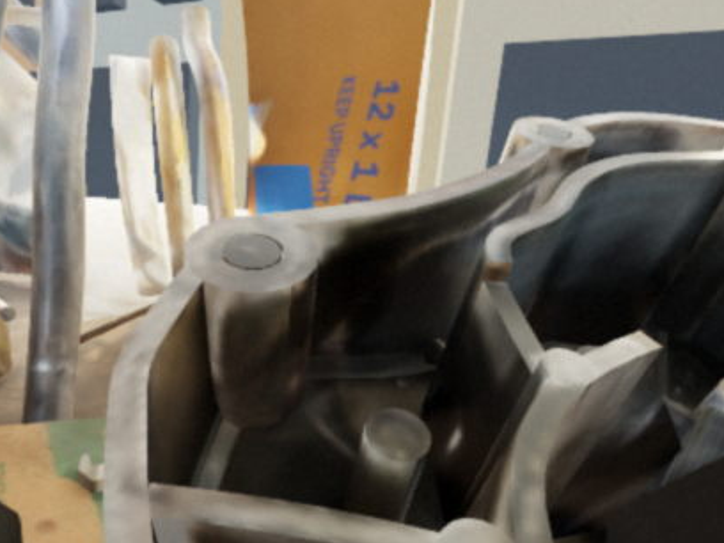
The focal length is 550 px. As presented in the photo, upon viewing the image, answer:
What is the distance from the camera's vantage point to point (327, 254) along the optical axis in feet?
0.402

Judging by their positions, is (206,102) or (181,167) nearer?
(206,102)

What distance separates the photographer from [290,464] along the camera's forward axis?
0.381ft

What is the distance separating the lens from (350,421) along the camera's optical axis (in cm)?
13.1

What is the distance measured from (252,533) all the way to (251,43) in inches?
36.63

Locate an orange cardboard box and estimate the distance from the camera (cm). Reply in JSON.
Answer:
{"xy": [366, 135], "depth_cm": 78.6}

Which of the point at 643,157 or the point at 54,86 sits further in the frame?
the point at 54,86

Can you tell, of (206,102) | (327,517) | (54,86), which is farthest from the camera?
(206,102)

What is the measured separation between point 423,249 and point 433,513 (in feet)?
0.204

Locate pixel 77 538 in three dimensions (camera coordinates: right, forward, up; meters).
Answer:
(-0.145, 0.248, -0.135)

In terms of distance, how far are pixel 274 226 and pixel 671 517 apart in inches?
3.17

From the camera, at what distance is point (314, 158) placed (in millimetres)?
831

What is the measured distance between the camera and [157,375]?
81 millimetres

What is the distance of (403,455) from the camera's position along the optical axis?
0.099 m

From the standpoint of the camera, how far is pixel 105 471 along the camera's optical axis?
0.204 feet

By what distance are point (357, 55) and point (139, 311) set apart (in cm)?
45.6

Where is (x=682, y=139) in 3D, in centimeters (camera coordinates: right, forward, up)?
(9.7, 19.7, 3.9)

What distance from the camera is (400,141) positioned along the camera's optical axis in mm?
765

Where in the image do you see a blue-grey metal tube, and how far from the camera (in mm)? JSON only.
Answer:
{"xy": [59, 70], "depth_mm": 463}
